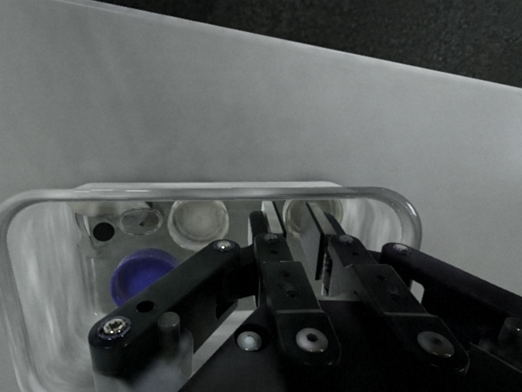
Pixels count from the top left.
I need to move sideways to line up with the point at [508, 202], and the move is 5.3 inches to the right.
In the gripper's forward direction, the gap from the tips to the point at [467, 138] measures 0.9 inches.
According to the wrist camera, the point at [467, 138] sits relative to the claw's center line at 1.5 inches up.
The point at [467, 138] is positioned to the gripper's right.
From the viewpoint of this photo, the point at [508, 202] is 7.6 inches away.
